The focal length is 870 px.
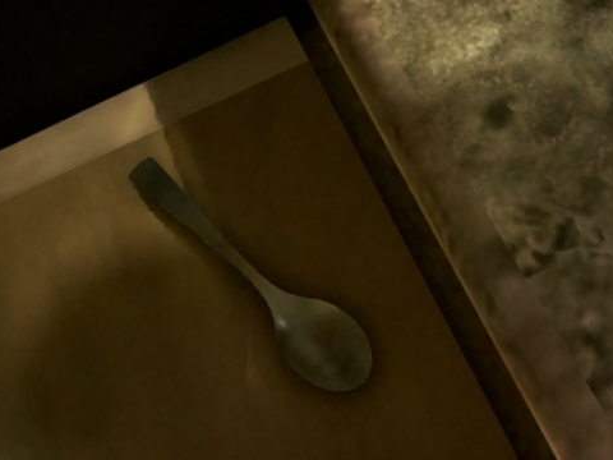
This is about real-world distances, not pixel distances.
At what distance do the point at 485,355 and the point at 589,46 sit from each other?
142 millimetres

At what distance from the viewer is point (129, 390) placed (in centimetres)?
39.2

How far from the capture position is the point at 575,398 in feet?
0.831

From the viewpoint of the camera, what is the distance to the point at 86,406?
0.393 metres

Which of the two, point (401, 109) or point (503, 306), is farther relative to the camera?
point (401, 109)

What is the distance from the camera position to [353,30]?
336mm

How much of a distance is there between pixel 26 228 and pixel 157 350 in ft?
0.344

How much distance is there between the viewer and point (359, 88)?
336mm

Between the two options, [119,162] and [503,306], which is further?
[119,162]

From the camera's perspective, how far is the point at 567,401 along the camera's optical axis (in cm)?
25.4

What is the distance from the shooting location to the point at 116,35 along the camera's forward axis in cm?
44.5

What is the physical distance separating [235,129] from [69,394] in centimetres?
15.1

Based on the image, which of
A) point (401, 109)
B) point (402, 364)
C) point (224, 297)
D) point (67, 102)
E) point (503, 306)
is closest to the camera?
point (503, 306)

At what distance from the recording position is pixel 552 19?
31.4cm

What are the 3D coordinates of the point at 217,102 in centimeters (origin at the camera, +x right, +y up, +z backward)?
(-4.6, 6.6, -45.2)

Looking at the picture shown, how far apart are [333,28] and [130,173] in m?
0.149

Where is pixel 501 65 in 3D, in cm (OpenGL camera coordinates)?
(7.0, 5.9, -31.0)

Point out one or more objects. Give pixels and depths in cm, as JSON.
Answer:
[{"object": "steel teaspoon", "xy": [345, 355], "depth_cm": 36.7}]
